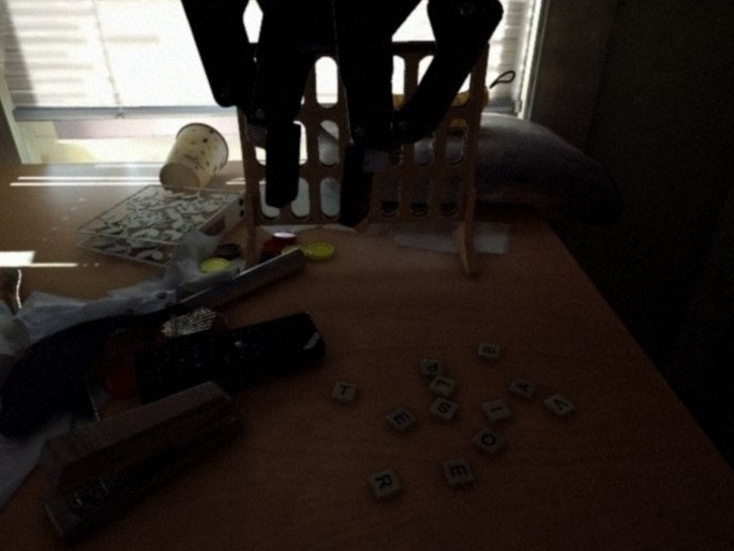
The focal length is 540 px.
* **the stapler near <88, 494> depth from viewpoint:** 369 mm
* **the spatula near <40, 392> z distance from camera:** 446 mm
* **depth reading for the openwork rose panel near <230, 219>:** 713 mm
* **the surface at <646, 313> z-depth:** 1245 mm
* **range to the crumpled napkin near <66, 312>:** 505 mm
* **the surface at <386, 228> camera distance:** 723 mm
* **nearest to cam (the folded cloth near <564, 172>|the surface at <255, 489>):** the surface at <255, 489>
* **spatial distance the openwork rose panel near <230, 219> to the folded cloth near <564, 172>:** 449 mm
